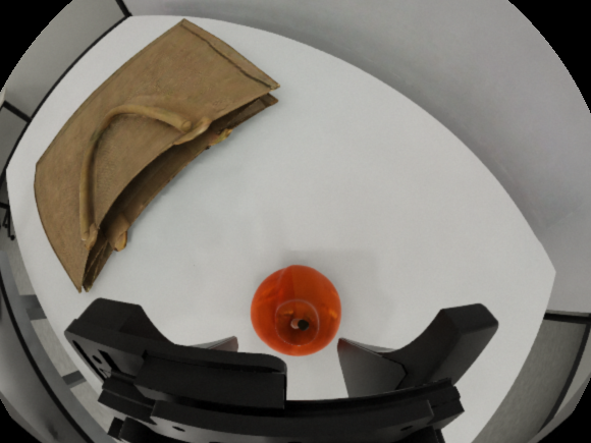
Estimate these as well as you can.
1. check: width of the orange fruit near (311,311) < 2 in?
No.
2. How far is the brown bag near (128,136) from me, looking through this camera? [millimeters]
Its depth is about 204 mm.
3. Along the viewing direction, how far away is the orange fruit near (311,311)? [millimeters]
Close to 148 mm.
